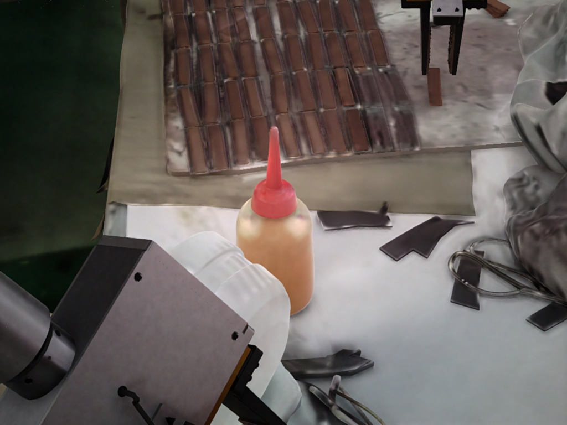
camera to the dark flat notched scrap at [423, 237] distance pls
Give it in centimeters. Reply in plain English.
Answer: The depth is 105.0 cm.
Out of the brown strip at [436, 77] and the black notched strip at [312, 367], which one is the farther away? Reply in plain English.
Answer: The brown strip, I'd say.
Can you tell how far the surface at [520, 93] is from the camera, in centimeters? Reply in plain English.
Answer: The surface at [520, 93] sits about 108.9 cm away.
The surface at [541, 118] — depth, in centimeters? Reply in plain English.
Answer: I'd say 104.2 cm.
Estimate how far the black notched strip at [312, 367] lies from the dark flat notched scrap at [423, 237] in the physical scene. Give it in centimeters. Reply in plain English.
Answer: roughly 18.0 cm
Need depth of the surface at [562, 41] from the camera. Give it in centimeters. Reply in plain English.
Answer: It's roughly 113.0 cm from the lens.
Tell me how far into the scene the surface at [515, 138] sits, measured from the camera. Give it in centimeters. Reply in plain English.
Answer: I'd say 114.3 cm.
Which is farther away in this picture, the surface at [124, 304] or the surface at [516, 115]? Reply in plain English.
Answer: Farther: the surface at [516, 115]
